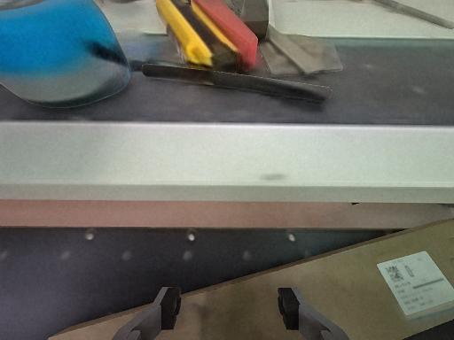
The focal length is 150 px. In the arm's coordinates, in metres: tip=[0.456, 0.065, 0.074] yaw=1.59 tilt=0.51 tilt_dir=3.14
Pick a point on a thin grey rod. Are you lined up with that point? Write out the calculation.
Thin grey rod: at (431, 19)
Going straight down, the gripper lands at: (228, 286)
Error right in the image ≈ 0.226 m
Error up in the image ≈ 0.261 m
Image right, in the arm's axes = (cos(yaw), sin(yaw)) = (cos(1.59), sin(1.59)) = (-0.019, 1.000)
Image up, in the arm's axes = (-sin(yaw), cos(yaw)) = (-1.000, -0.019)
Move = error right × image right + error up × image up = 0.226 × (-0.019, 1.000) + 0.261 × (-1.000, -0.019) = (-0.265, 0.221) m
Target = tip + move = (0.456, 0.065) + (-0.265, 0.221) = (0.191, 0.286) m
Length of the move = √((-0.265)² + 0.221²) = 0.345 m
Lined up (within 0.02 m)? 0.345 ≥ 0.02, so no
